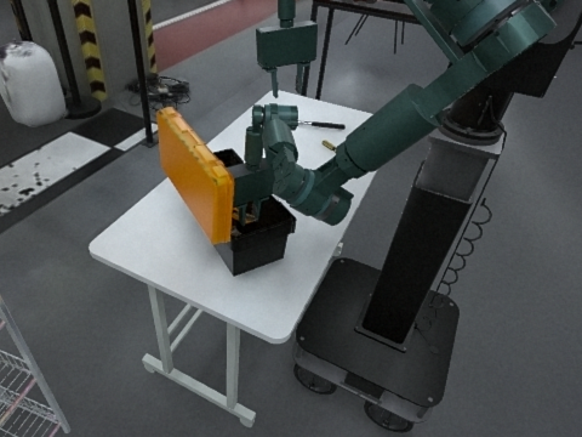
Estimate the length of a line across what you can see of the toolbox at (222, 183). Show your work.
Real size ≈ 47.1 cm
Edges: (171, 107), (274, 262)
Apparent size = √((274 − 171)² + (262 − 107)²) = 186 px
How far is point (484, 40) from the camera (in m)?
0.442
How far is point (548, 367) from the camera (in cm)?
175.1
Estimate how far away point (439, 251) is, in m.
1.091
